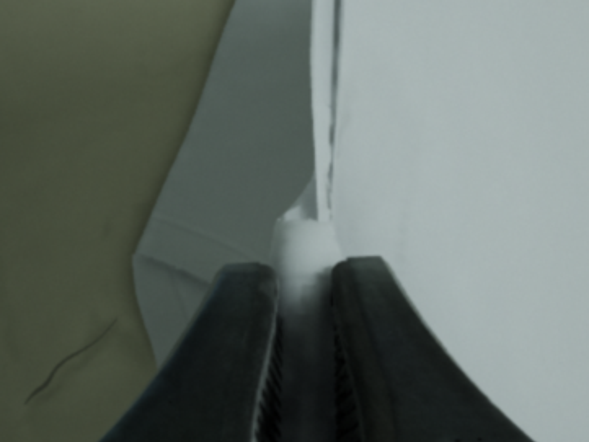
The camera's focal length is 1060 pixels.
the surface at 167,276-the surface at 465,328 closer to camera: the surface at 465,328
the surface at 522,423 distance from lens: 17.4 centimetres
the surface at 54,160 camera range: 54.3 centimetres
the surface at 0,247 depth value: 54.2 centimetres
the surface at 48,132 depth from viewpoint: 54.8 centimetres
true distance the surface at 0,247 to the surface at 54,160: 5.1 centimetres
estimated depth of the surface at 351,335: 10.4 centimetres
